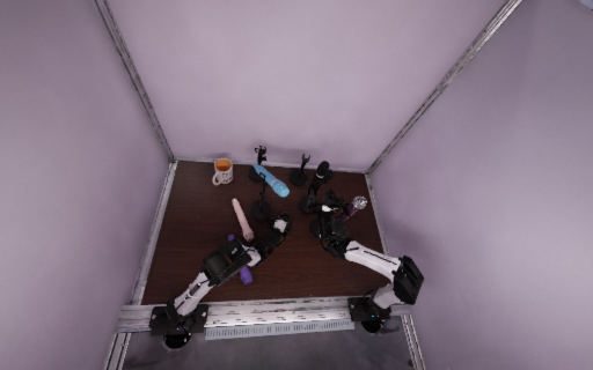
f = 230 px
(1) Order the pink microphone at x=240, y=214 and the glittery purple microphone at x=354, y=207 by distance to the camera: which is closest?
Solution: glittery purple microphone
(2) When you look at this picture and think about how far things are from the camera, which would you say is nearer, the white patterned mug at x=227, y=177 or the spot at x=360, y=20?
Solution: spot at x=360, y=20
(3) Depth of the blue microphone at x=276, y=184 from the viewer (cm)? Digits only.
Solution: 81.7
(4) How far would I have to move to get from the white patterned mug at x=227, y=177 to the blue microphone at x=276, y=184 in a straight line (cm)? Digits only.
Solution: 45.7
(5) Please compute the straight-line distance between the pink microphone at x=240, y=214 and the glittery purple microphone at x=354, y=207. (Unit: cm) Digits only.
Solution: 55.8
